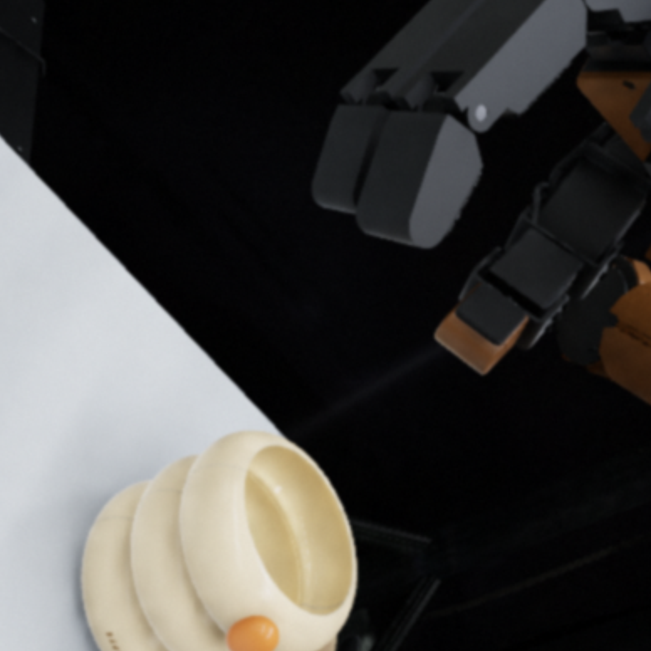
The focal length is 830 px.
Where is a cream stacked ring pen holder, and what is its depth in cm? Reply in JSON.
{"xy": [166, 544], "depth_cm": 36.0}
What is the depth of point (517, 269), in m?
0.343
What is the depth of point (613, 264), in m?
0.360
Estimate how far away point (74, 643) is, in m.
0.369
